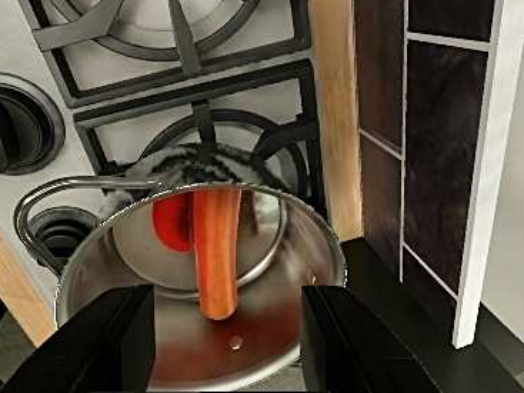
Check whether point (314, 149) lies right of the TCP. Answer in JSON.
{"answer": true}
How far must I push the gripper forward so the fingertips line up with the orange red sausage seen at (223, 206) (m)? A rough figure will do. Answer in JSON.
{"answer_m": 0.07}
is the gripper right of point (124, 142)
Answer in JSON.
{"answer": true}
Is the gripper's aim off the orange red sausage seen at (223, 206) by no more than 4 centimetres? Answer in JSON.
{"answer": true}
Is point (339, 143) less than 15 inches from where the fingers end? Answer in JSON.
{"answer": true}
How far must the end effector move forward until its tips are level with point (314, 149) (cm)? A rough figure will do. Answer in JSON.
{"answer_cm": 12}
